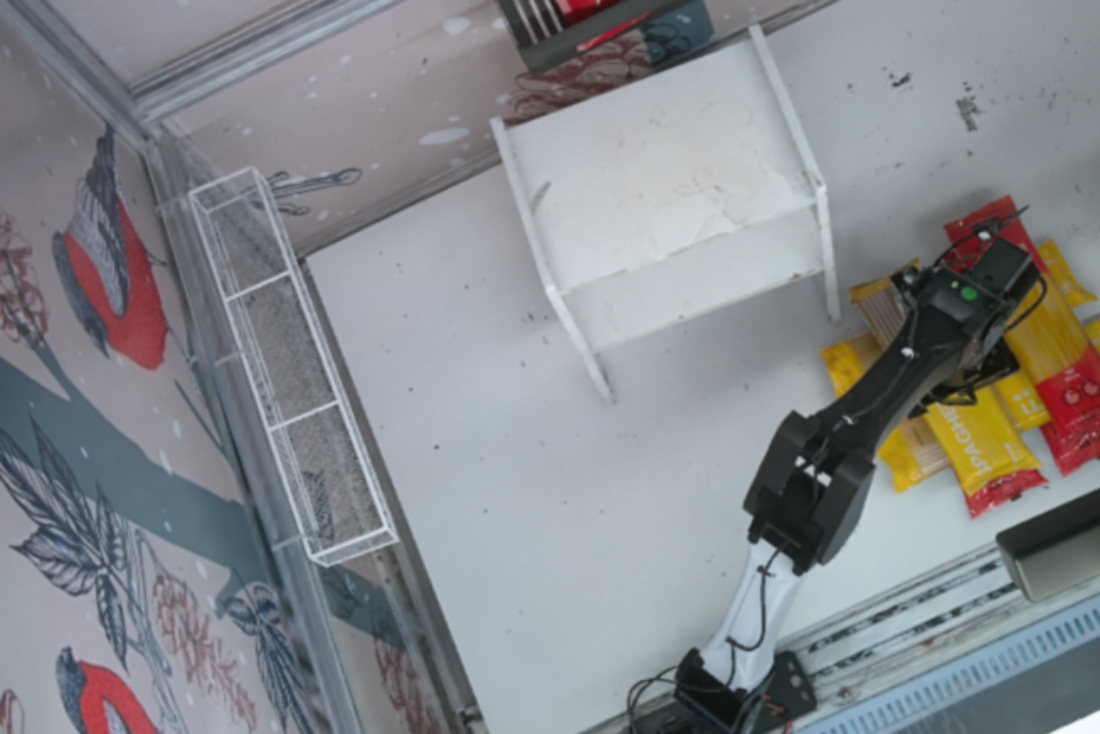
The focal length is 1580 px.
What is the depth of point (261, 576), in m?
1.49
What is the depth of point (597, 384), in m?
1.82
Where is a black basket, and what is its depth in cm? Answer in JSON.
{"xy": [559, 49], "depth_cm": 165.6}
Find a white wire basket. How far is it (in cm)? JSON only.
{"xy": [354, 431], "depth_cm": 156.8}
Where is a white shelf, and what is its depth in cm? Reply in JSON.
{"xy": [631, 180], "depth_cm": 160.2}
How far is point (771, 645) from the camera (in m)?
1.57
